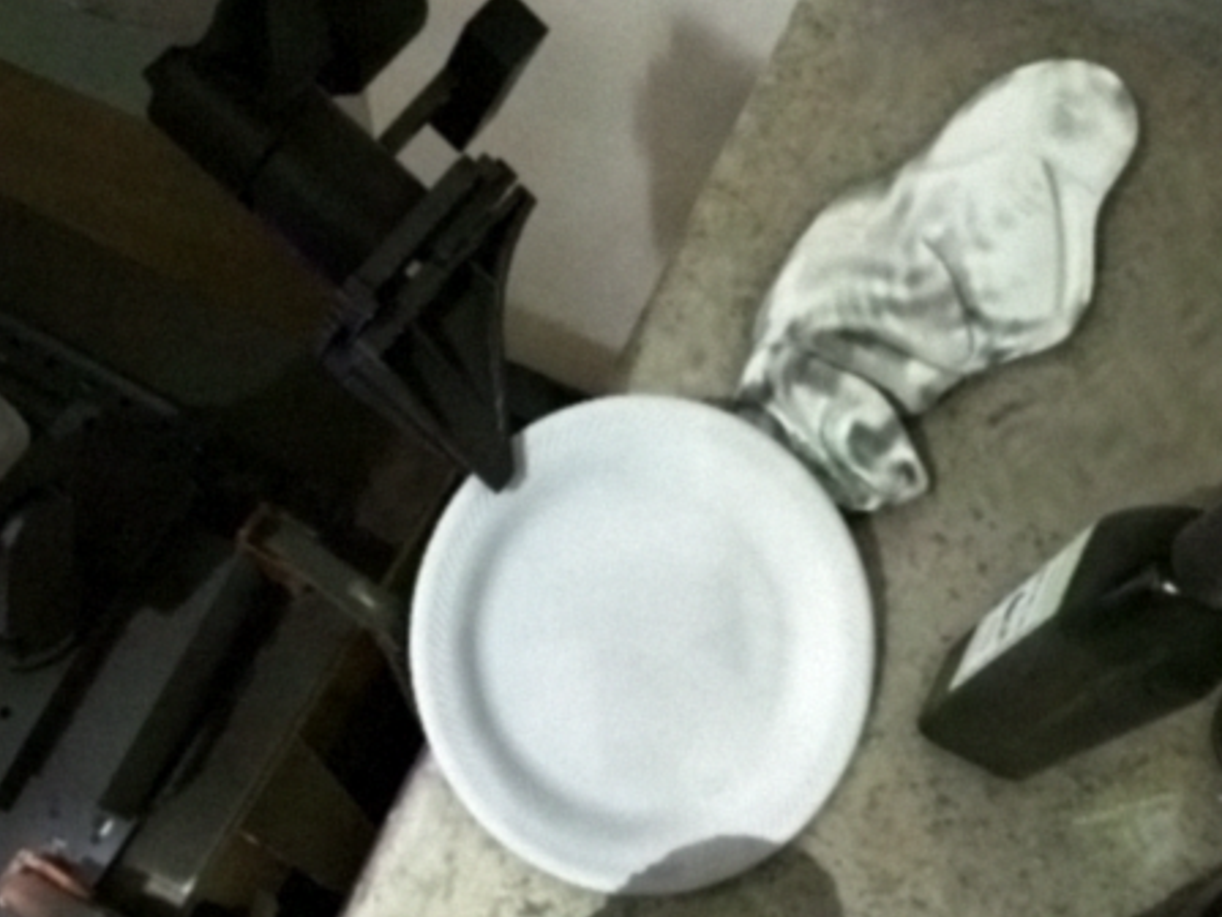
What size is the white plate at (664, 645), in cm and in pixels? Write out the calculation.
Actual size ≈ 21.9 cm
Edges: (642, 396), (642, 894)
Apparent size = 894 - 396 = 498 px
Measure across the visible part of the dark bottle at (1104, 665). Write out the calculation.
Actual size ≈ 7.4 cm
Edges: (1029, 578), (1152, 722)
Apparent size = √((1152 - 1029)² + (722 - 578)²) = 189 px
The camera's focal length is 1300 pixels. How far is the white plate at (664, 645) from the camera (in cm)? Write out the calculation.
Distance = focal length × actual size / apparent size = 1300 × 21.9 / 498 = 57.2 cm
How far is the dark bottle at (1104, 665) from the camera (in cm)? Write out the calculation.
Distance = focal length × actual size / apparent size = 1300 × 7.4 / 189 = 50.9 cm
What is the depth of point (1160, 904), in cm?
59.3
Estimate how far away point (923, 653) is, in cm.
62.5
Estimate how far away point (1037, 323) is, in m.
0.66
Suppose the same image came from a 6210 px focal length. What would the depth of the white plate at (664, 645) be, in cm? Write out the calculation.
Distance = focal length × actual size / apparent size = 6210 × 21.9 / 498 = 273.1 cm
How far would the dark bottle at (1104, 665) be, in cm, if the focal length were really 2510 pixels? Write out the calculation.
Distance = focal length × actual size / apparent size = 2510 × 7.4 / 189 = 98.3 cm
